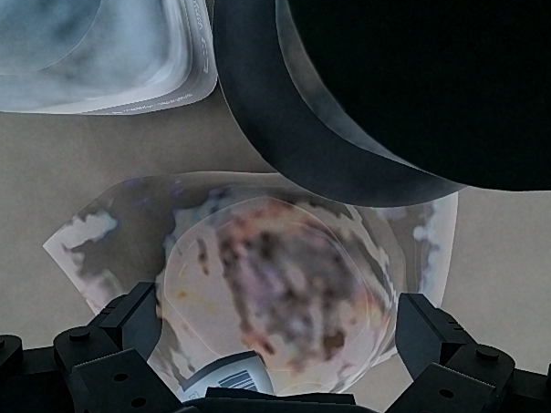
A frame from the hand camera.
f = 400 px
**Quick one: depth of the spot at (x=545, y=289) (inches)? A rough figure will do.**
7in

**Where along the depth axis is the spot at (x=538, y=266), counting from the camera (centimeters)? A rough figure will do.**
18cm

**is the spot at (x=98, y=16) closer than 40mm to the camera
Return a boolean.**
false

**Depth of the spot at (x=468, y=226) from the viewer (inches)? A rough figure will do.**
7in

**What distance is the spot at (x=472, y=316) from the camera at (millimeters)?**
181mm

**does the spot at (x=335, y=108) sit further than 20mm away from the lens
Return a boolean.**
true

